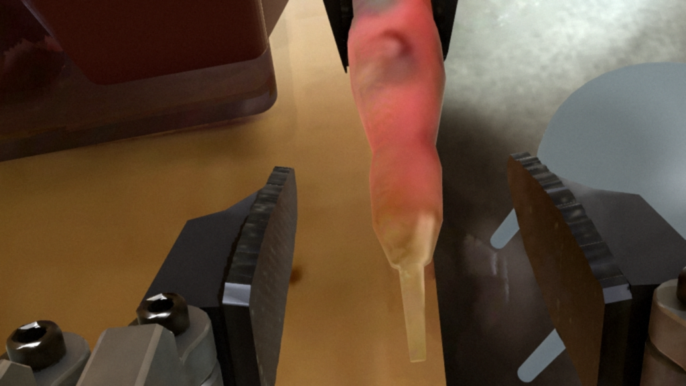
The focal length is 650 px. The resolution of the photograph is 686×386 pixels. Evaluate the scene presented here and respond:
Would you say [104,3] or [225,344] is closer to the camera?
[225,344]

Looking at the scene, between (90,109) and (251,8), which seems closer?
(251,8)

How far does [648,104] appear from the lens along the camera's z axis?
69.0 cm

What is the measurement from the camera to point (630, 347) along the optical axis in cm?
8.0

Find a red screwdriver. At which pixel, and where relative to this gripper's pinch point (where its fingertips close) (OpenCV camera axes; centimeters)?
[411,171], offset (0.2, -0.2, -0.9)

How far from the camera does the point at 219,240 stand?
9.5cm

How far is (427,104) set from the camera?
5.31 inches

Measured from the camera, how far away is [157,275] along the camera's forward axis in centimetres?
8.7

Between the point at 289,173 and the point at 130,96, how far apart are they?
0.224 metres

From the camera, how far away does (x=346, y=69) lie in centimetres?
15.1

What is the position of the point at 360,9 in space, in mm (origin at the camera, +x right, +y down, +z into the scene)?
(4, -40, 142)

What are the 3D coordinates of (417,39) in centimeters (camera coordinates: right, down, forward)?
(1.6, -3.2, 13.7)

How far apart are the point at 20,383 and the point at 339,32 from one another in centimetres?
10.6

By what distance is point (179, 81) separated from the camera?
1.060ft

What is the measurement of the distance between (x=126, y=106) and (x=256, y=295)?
0.852ft

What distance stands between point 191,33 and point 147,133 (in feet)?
0.221

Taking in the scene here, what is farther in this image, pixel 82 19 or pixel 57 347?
pixel 82 19

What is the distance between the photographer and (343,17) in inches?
5.62
